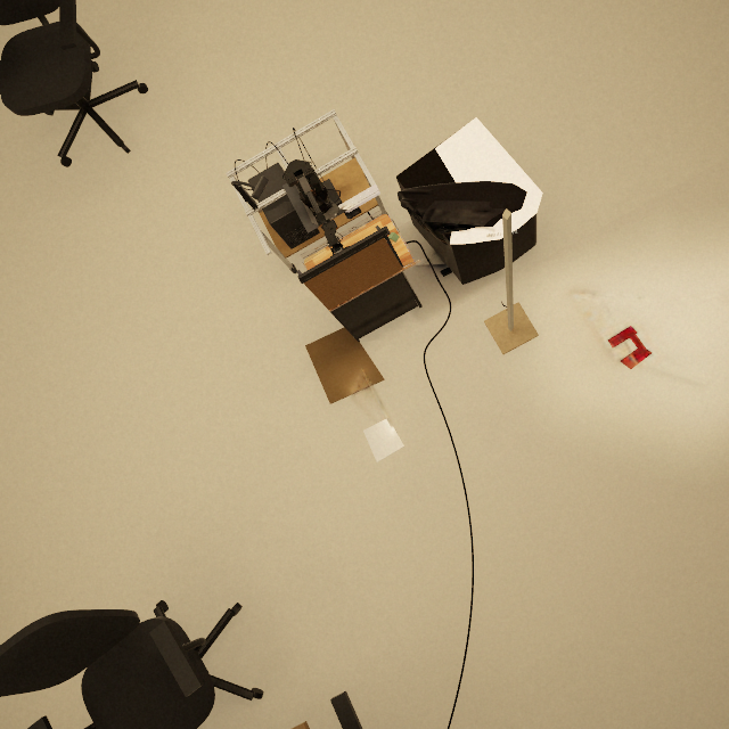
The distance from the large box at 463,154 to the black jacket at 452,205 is 25 cm.
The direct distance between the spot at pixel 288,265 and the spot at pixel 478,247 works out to 95 cm.
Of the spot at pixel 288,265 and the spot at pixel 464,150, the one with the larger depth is the spot at pixel 288,265.
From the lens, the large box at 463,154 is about 281 cm away.
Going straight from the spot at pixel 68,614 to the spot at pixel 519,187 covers 225 cm.
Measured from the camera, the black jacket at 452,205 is 273 cm away.
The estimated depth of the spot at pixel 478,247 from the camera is 287 cm.
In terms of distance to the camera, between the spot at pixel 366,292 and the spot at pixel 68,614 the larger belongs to the spot at pixel 366,292.
